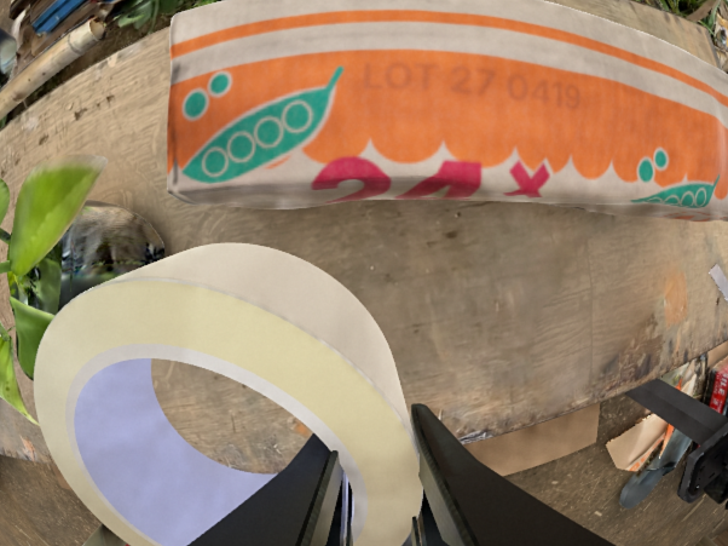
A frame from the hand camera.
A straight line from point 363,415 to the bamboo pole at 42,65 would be 71.8cm long.
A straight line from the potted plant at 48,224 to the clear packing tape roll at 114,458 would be 10.6cm long.
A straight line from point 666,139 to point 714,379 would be 90.5cm long.
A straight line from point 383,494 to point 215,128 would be 13.0cm long.
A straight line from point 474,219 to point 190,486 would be 21.5cm long.
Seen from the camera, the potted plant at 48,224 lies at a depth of 11.1cm.
